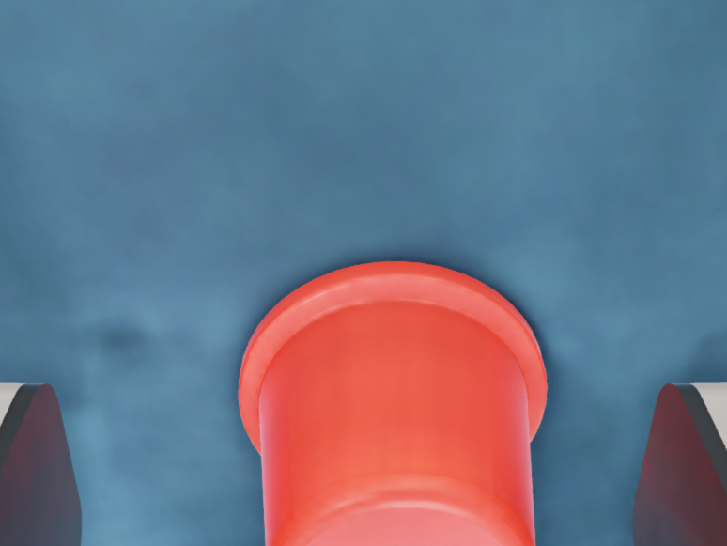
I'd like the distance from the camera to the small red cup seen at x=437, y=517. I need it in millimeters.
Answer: ~77 mm.
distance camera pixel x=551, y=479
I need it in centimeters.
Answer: ~11.1 cm.
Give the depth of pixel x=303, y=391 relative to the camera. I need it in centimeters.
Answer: ~8.8 cm.
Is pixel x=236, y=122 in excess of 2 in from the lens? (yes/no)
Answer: Yes.
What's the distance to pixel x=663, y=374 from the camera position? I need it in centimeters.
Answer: ~10.2 cm.
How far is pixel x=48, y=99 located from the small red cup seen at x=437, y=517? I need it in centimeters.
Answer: ~4.9 cm.
